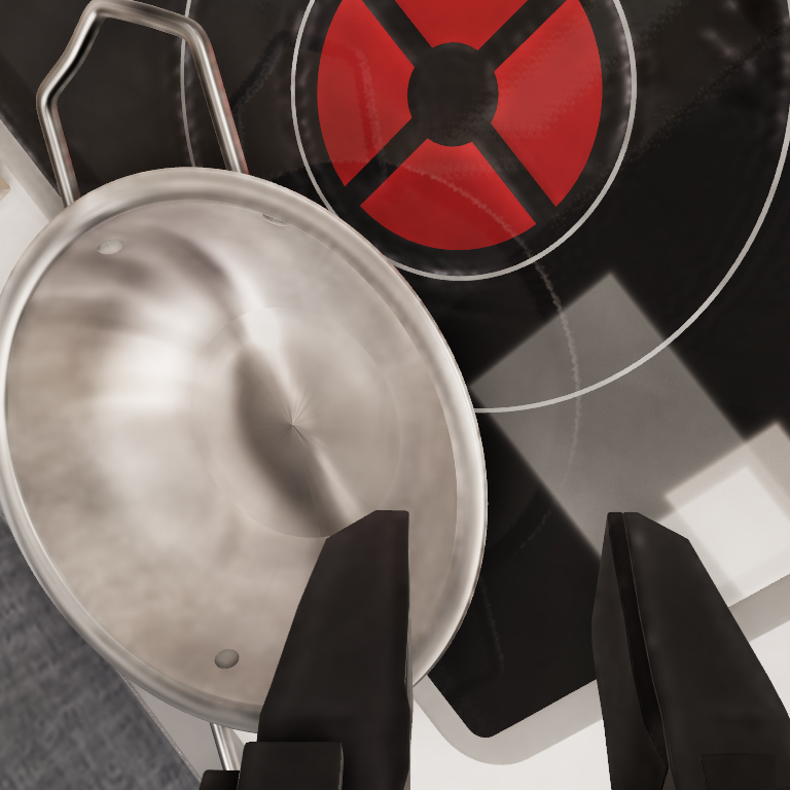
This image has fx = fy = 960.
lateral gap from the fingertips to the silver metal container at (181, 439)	Left: 61 millimeters
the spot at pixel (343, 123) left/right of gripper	Left
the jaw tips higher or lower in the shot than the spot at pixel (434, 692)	Higher
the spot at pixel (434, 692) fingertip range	66 millimeters
